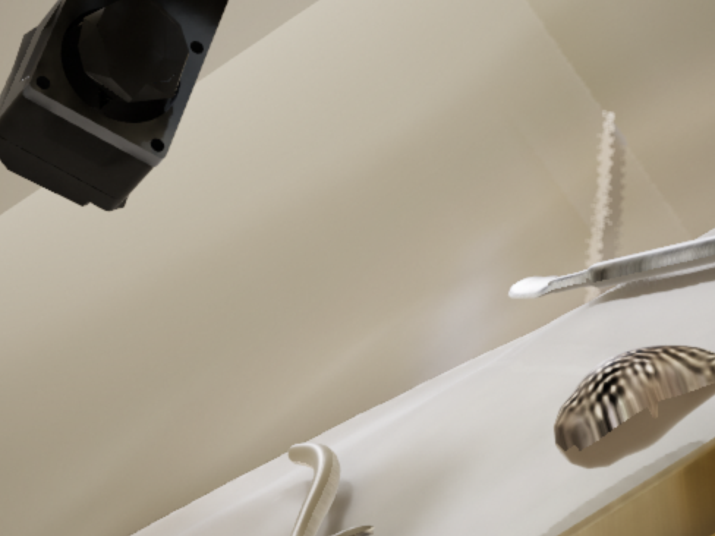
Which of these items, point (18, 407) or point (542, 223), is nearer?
point (542, 223)

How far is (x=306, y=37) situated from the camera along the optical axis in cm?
172.7

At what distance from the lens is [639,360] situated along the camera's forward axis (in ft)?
1.77

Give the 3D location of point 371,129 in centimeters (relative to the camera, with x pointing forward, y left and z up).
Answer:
(131.2, -0.5, 5.3)

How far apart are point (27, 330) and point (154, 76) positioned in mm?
883

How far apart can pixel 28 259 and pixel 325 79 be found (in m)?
0.20

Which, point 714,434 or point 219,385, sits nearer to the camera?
point 714,434

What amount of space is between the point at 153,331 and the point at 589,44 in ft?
0.61

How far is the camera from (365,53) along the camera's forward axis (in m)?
1.52

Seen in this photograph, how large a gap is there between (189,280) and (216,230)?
0.07 meters

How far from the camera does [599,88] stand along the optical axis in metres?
1.08

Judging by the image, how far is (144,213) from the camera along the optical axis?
4.991 feet

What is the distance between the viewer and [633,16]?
116.0 centimetres

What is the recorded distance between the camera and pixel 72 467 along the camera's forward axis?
1079 mm

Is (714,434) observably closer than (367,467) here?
Yes

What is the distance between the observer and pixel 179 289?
4.146 feet

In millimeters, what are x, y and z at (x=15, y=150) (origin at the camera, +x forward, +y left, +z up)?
(566, 56, 19)

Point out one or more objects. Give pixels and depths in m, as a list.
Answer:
- silver nippers [315, 514]: 0.650 m
- checkered curved earring [626, 419]: 0.537 m
